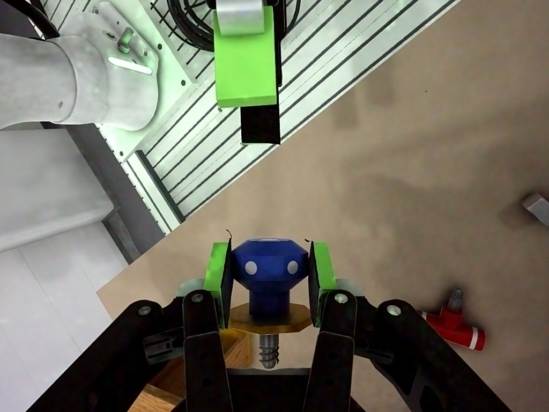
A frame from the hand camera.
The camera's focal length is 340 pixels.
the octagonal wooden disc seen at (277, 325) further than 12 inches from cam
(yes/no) no
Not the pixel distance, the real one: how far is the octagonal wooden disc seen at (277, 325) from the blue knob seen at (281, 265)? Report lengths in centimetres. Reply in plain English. As the crow flies, the octagonal wooden disc seen at (277, 325) to the blue knob seen at (281, 265) is 2.6 centimetres.
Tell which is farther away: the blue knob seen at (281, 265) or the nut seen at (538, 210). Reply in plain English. As for the blue knob seen at (281, 265) and the nut seen at (538, 210), the farther away is the nut.
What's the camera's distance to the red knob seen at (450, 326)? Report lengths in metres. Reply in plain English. The red knob seen at (450, 326) has a depth from the camera of 0.329 metres.
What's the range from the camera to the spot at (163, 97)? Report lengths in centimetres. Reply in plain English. Relative to the camera, the spot at (163, 97) sits at a depth of 59.9 centimetres.
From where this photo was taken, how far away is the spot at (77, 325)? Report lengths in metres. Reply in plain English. The spot at (77, 325) has a depth from the camera of 1.540 metres.
